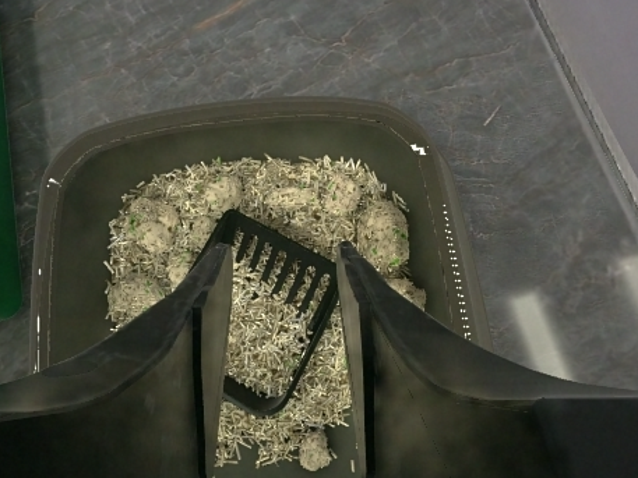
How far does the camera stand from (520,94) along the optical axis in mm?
361

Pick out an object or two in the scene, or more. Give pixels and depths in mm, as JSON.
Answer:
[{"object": "black litter scoop", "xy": [260, 404], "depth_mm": 281}]

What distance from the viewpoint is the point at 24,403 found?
1.75 inches

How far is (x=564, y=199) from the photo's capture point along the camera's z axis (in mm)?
337

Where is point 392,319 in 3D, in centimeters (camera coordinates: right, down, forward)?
(1.5, 1.6, 8.6)

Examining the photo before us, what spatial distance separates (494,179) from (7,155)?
0.400 metres

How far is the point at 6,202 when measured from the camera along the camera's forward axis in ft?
1.085

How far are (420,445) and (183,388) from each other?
0.160ft

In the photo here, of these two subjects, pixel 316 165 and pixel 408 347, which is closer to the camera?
pixel 408 347

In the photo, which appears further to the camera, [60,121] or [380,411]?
[60,121]

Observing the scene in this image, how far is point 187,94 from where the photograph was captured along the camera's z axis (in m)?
0.367

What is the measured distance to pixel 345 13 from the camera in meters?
0.384

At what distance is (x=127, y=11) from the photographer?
39.0 cm

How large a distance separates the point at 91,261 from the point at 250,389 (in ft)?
0.476

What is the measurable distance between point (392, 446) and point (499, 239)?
0.923ft

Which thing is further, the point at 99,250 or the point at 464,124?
the point at 464,124

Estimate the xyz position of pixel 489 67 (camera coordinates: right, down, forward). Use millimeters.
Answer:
(144, -146, 367)

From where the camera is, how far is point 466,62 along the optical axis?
1.211ft
